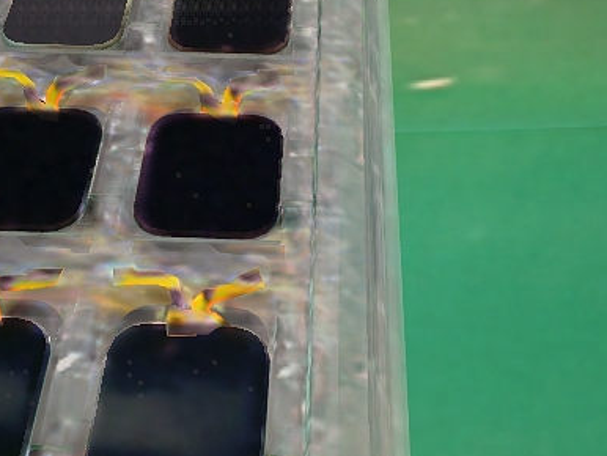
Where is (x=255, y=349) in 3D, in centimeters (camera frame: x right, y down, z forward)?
(-1.1, 2.7, 21.8)

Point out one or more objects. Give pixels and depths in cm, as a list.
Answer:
- clear tray (343, 258): 23.0 cm

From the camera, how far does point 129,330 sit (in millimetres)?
220

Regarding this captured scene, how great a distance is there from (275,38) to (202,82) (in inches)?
1.19

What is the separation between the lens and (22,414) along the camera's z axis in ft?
0.672

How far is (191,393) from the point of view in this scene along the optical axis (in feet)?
0.687

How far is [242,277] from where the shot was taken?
230 mm

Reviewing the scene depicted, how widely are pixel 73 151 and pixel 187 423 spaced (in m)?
0.090

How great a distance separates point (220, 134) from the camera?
0.870 ft

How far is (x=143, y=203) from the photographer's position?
24.7cm

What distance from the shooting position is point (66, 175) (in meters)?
0.253

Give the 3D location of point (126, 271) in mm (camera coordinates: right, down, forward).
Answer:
(-41, 10, 230)

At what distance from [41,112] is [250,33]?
0.067 metres

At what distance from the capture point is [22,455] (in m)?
0.199

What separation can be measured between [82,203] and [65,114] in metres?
0.035

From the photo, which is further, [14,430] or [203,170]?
[203,170]

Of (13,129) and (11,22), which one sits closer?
(13,129)

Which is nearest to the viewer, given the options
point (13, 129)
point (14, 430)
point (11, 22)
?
point (14, 430)
